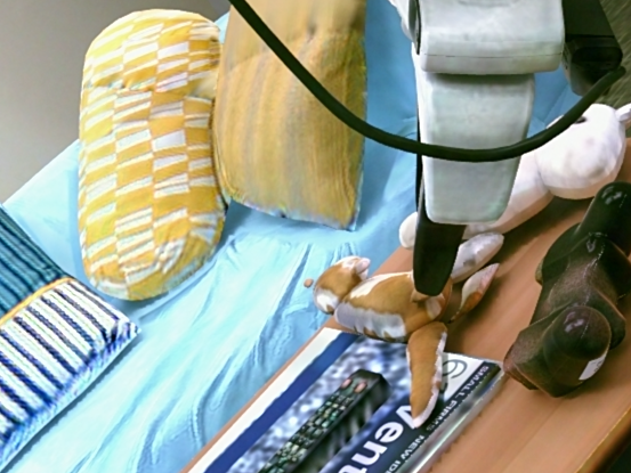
Query: Could you tell me how long the black gamepad is in the real world (cm)? Digits only.
Result: 15.2
